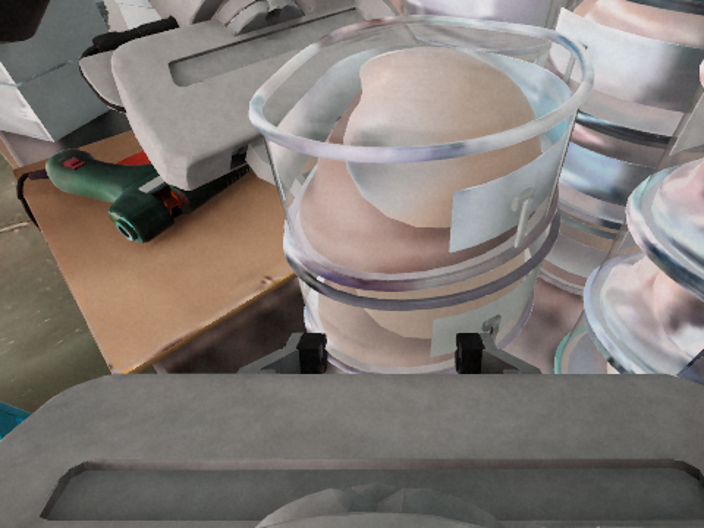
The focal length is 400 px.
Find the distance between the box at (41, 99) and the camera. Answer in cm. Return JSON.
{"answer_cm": 49.8}

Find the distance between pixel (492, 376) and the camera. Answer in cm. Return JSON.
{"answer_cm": 12.3}

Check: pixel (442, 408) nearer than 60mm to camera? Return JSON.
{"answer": false}

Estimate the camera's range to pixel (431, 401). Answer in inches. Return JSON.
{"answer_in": 4.4}

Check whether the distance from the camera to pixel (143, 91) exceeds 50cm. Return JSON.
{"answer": false}

